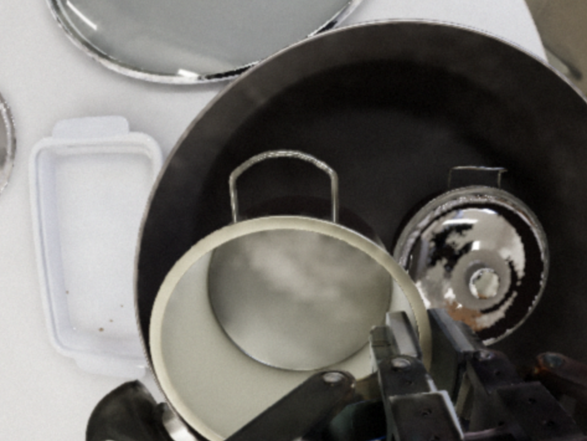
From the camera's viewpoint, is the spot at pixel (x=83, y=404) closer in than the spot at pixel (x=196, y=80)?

no

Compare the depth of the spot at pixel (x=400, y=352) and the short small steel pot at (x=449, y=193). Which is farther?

That's the short small steel pot at (x=449, y=193).

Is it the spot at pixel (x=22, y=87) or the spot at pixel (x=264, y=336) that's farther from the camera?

The spot at pixel (x=22, y=87), by depth.

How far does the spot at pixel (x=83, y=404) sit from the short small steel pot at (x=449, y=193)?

It comes to 32.3 cm.

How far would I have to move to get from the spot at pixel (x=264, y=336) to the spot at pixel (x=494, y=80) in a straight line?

It's about 17.7 cm.

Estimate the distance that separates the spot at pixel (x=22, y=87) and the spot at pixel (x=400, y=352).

30.8 cm

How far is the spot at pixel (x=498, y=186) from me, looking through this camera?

The camera is 24.3 cm from the spot at pixel (x=498, y=186).

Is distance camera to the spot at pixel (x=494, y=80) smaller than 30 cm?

yes

